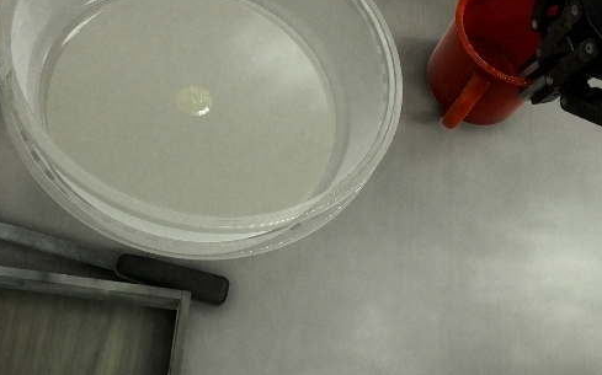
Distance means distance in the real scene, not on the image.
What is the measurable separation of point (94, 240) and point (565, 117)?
1.235ft

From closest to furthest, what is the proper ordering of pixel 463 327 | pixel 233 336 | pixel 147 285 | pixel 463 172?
1. pixel 147 285
2. pixel 233 336
3. pixel 463 327
4. pixel 463 172

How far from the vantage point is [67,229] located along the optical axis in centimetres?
54.9

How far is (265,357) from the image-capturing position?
0.55m

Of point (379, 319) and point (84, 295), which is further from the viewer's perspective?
point (379, 319)

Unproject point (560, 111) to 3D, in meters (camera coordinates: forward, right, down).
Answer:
(0.665, 0.207, -0.061)

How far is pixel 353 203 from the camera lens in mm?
599

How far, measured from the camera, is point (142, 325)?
0.53m

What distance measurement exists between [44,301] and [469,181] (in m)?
0.31

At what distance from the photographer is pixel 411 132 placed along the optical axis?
0.63 m

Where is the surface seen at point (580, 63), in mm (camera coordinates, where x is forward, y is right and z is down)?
(502, 168, -75)

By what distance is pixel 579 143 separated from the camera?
2.158 feet

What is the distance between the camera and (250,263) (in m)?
0.57

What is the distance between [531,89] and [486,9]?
3.78 inches

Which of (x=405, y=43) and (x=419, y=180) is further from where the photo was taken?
(x=405, y=43)

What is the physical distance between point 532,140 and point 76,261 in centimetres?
35.3

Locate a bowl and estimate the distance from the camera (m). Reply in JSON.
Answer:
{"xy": [185, 139], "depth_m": 0.560}

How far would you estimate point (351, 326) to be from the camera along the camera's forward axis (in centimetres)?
56.5
